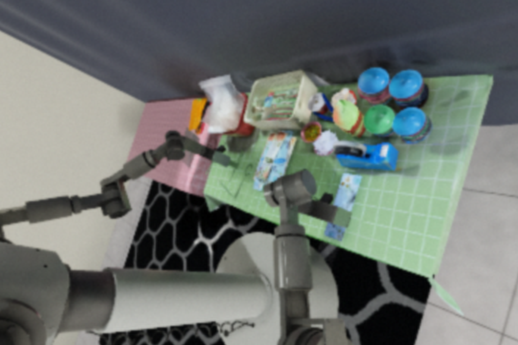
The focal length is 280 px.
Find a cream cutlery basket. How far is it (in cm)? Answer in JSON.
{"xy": [282, 82], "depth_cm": 111.4}
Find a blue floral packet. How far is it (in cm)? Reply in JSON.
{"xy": [327, 241], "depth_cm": 85.7}
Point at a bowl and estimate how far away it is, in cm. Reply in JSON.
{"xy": [374, 78], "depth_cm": 80.2}
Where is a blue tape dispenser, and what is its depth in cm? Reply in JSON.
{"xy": [376, 153], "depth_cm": 78.2}
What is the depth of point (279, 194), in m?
0.587
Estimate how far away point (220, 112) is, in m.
1.142
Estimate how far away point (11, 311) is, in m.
0.434
